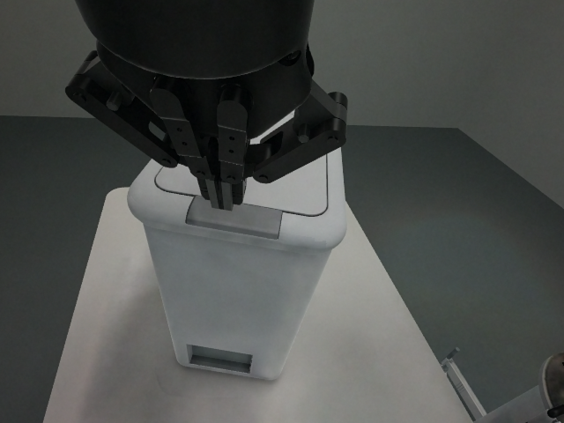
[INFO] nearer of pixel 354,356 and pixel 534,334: Pixel 354,356.
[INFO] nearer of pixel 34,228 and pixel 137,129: Pixel 137,129.
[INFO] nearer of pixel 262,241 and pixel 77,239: Pixel 262,241.
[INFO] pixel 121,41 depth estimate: 3in.
